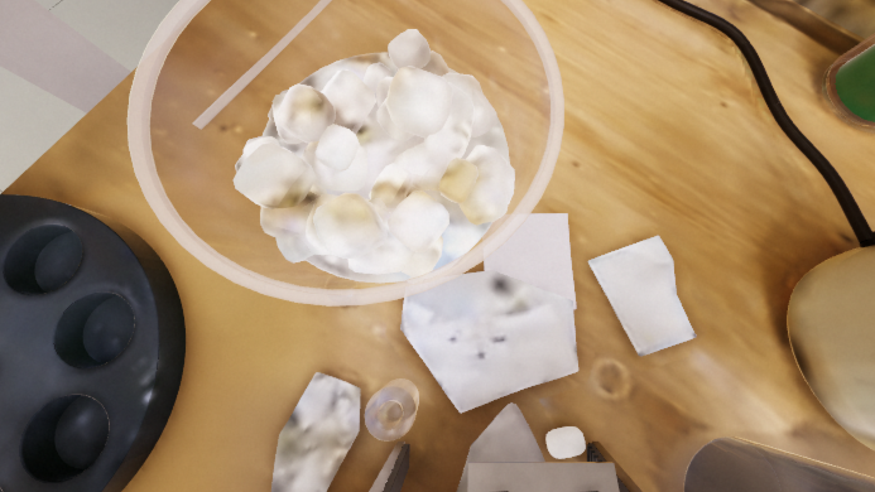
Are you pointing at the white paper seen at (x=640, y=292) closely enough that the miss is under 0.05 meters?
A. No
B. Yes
A
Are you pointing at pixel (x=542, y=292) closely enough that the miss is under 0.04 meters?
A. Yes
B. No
B
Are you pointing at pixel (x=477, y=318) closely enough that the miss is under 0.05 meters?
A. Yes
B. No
B
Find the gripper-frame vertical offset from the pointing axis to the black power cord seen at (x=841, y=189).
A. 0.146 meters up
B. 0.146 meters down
A
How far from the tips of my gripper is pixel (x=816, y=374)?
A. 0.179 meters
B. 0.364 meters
A
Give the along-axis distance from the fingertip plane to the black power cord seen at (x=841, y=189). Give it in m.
0.016 meters
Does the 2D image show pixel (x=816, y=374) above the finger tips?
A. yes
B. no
A
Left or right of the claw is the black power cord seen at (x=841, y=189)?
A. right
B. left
A
